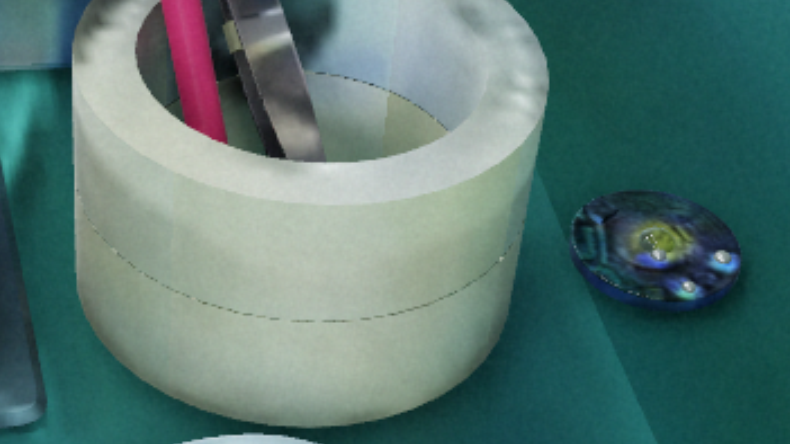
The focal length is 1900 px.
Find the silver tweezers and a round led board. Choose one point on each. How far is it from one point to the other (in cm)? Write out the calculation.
Silver tweezers: at (277, 111), depth ≈ 40.6 cm
Round led board: at (689, 255), depth ≈ 44.4 cm
Gap in the image plane ≈ 9.9 cm
Depth gap = 44.4 − 40.6 = 3.8 cm
Total distance = √(gap in the image plane² + depth gap²) = √(9.9² + 3.8²) = 10.6 cm
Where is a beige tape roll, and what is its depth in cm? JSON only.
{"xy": [196, 334], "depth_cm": 38.4}
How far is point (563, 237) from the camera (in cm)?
45.2
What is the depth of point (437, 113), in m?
0.430
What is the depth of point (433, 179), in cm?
36.6
